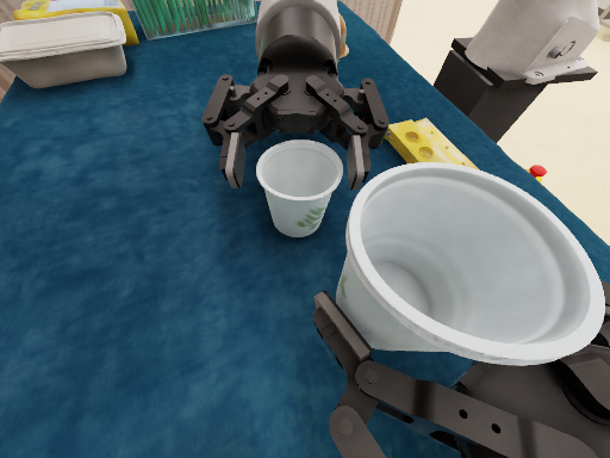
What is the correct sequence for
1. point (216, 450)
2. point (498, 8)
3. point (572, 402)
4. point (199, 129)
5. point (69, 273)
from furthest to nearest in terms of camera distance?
point (498, 8) > point (199, 129) > point (69, 273) > point (216, 450) > point (572, 402)

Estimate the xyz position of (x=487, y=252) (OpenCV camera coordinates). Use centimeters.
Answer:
(8.0, 1.0, 10.3)

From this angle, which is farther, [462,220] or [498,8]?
[498,8]

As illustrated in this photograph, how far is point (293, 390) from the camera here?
18.5cm

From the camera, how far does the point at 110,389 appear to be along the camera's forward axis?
7.17 inches

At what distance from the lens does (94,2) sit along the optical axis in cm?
42.7

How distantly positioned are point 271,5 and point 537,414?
31.2cm

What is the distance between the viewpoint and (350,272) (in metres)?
0.092

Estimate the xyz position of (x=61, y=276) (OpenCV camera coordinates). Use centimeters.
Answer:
(-23.3, 4.5, 22.7)

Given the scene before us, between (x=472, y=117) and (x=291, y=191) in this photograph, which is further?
(x=472, y=117)

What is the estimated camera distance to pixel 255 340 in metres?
0.203

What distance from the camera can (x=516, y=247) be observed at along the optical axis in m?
0.092

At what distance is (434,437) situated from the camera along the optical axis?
96mm

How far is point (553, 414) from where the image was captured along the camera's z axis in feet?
0.262

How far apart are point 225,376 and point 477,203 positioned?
207 millimetres

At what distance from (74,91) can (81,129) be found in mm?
110

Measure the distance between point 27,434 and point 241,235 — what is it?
207mm
